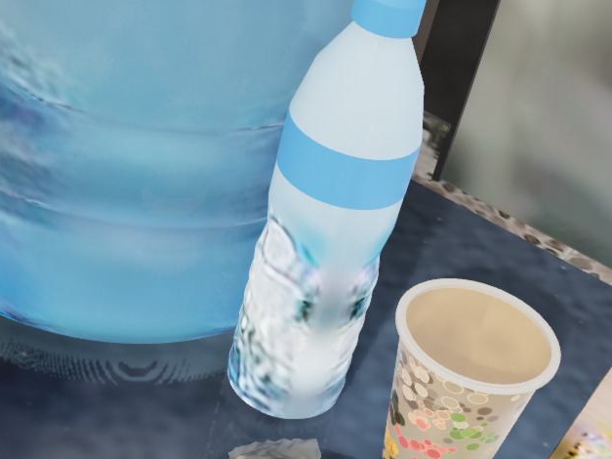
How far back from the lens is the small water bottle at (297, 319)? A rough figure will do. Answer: Roughly 0.59 m
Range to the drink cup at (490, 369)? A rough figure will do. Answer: Roughly 0.55 m
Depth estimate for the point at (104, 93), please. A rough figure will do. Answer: Roughly 0.55 m
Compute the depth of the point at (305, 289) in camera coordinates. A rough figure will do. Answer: Roughly 0.58 m
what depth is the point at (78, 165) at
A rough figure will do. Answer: Roughly 0.57 m
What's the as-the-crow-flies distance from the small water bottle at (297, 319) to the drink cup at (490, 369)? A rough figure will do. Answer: Roughly 0.10 m
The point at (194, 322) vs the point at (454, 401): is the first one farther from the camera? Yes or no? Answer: Yes
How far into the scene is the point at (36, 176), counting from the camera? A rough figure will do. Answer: Roughly 0.58 m
